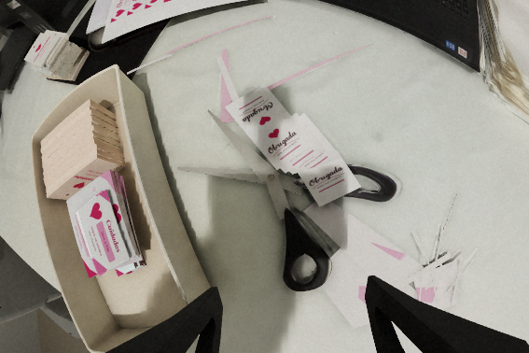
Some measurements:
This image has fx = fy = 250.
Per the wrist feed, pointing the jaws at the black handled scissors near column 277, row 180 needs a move up.
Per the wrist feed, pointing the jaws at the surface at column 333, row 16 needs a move up.
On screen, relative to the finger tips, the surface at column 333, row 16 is higher.
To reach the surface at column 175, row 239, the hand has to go left.
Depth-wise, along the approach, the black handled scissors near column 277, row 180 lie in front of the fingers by 5.4 inches.
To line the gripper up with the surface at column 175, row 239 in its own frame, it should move 3.8 inches left and 0.8 inches down.
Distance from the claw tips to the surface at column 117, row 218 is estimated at 6.8 inches.
